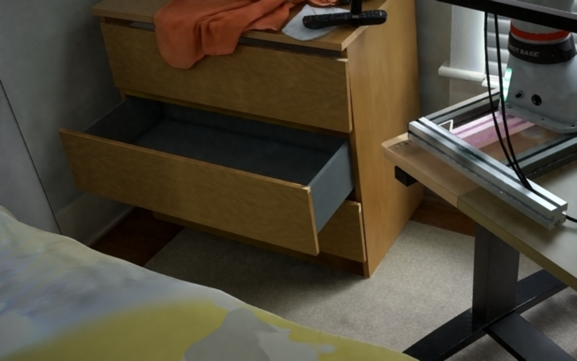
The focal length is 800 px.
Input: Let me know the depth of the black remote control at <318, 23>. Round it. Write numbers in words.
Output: Two hundred one centimetres.
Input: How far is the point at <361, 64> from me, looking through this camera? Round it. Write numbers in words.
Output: Two hundred eight centimetres.
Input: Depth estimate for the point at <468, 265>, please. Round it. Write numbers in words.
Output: Two hundred forty centimetres.
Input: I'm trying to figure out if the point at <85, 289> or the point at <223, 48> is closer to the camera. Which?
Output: The point at <85, 289>.
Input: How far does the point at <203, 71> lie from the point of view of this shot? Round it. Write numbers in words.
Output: Two hundred twenty-four centimetres.
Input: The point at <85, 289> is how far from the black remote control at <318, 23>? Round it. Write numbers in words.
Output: Ninety-five centimetres.
